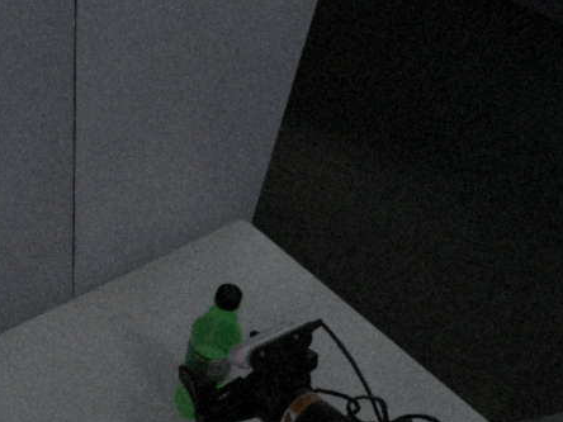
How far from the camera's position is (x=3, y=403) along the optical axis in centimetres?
65.8

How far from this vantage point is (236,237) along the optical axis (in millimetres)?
1014

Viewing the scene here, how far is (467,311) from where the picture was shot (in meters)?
2.184

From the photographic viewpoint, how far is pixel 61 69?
566mm

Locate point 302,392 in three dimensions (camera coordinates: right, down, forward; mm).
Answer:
(22, 189, 537)

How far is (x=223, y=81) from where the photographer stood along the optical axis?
774 mm

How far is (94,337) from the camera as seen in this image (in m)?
0.765

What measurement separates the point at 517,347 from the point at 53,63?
207.5cm

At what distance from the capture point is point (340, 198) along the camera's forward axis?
256.1cm

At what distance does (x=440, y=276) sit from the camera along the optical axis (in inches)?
90.94

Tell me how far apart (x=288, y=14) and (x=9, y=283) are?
541 millimetres

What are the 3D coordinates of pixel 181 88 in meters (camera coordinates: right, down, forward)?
(-0.133, -0.163, 0.717)

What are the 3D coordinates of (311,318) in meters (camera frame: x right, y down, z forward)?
(0.052, 0.188, 0.907)

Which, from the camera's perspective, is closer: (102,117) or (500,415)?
(102,117)

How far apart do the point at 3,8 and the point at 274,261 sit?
622 mm

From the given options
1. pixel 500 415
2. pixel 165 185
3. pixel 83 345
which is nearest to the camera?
pixel 83 345

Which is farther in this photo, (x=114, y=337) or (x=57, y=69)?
(x=114, y=337)

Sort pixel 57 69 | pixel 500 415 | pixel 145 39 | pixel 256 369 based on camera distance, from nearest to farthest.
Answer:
1. pixel 256 369
2. pixel 57 69
3. pixel 145 39
4. pixel 500 415

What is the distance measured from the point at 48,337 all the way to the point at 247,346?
1.262 feet

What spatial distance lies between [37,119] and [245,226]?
1.712ft

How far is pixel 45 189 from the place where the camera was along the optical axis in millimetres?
642

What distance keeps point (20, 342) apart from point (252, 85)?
0.505 meters

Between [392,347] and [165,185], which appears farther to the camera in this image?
[392,347]
